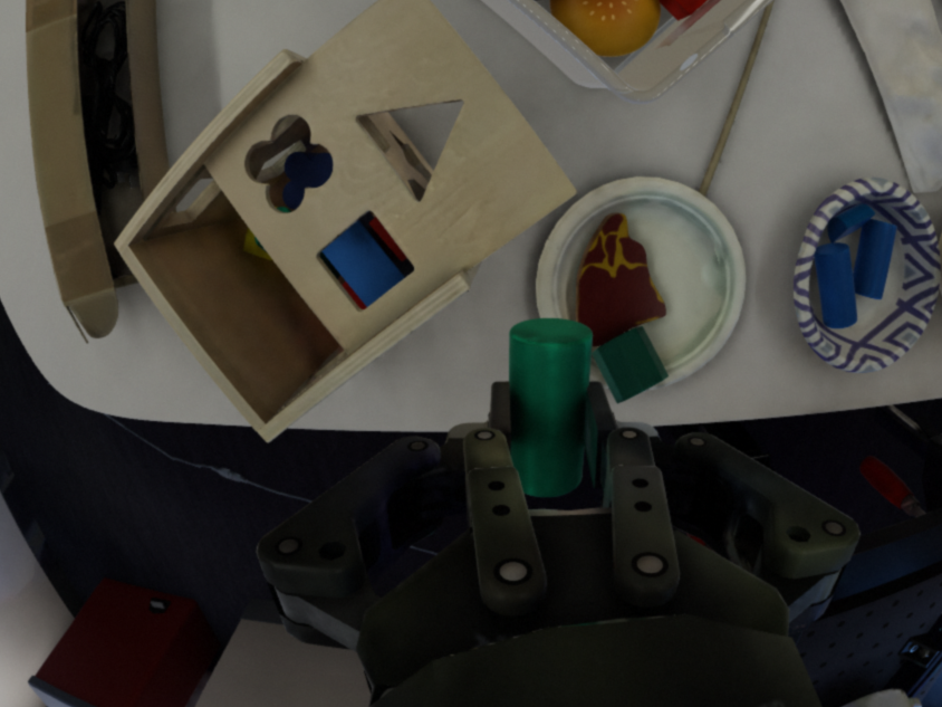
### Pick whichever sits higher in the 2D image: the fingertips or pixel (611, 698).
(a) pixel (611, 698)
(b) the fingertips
(b) the fingertips

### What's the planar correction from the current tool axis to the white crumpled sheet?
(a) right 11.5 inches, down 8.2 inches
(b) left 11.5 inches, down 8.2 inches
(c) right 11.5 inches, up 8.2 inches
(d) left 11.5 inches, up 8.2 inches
(c) right 11.5 inches, up 8.2 inches

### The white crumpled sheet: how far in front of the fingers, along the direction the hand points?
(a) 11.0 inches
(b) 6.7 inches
(b) 6.7 inches

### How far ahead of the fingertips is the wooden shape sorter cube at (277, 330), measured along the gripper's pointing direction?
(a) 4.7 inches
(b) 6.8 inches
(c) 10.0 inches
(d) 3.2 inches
(a) 4.7 inches

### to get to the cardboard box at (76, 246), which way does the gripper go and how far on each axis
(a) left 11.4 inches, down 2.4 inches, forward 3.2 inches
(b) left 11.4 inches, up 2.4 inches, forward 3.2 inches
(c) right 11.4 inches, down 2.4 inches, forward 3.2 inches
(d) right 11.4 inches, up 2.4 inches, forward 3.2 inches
(b) left 11.4 inches, up 2.4 inches, forward 3.2 inches

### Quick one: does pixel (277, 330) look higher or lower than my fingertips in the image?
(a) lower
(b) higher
(b) higher

